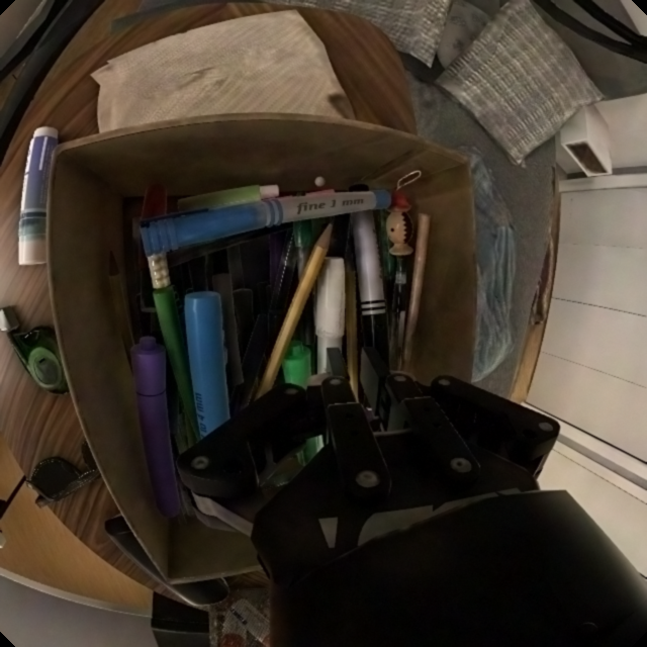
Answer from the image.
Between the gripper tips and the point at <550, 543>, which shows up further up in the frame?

The gripper tips

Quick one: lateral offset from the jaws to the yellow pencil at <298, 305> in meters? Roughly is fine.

Left by 0.03 m

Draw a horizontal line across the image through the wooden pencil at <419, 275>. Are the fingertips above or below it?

Below

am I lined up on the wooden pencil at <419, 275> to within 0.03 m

No

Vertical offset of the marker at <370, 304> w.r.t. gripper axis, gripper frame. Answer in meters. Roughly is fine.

Up by 0.03 m

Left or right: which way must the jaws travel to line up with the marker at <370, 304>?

Right

